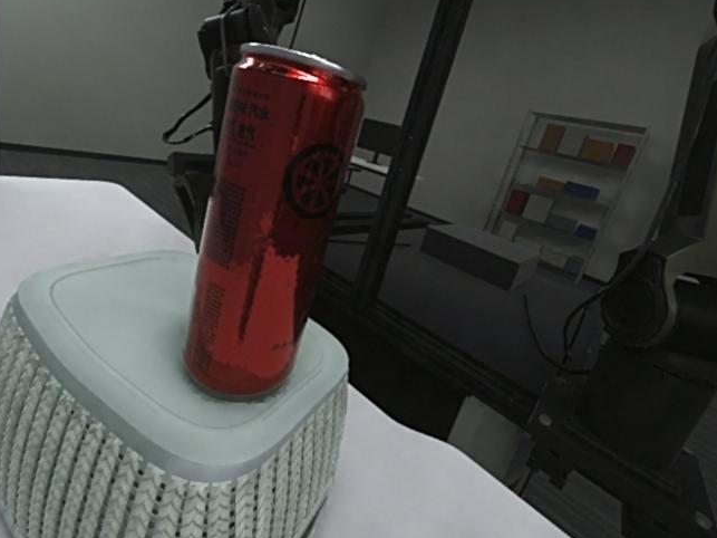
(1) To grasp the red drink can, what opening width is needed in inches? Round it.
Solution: 2
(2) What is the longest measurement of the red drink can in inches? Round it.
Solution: 6
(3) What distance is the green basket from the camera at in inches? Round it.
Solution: 6
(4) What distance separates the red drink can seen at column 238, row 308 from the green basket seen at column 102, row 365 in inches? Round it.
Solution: 3
